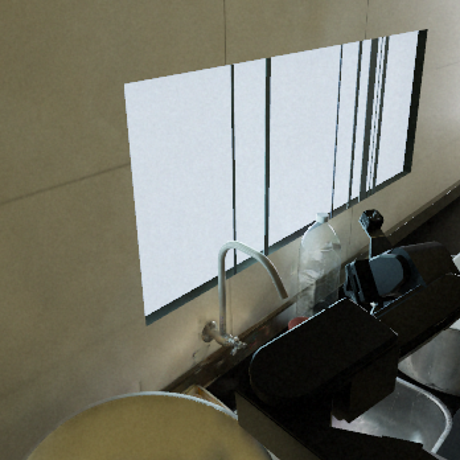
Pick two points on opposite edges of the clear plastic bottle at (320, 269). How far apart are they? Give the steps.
True span ≈ 10.4 cm
Opposite edges: (297, 268), (339, 271)
Apparent span = sqrt((339 - 297)^2 + (271 - 268)^2) = 42 px
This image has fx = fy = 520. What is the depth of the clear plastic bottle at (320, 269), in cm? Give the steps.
Distance = focal length * true span / apparent span = 520 * 10.4 / 42 = 128.8 cm
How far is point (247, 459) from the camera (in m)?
0.855
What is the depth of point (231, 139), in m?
1.103
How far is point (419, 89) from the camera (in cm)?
173.5
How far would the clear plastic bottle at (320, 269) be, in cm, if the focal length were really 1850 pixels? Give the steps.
Distance = focal length * true span / apparent span = 1850 * 10.4 / 42 = 458.1 cm
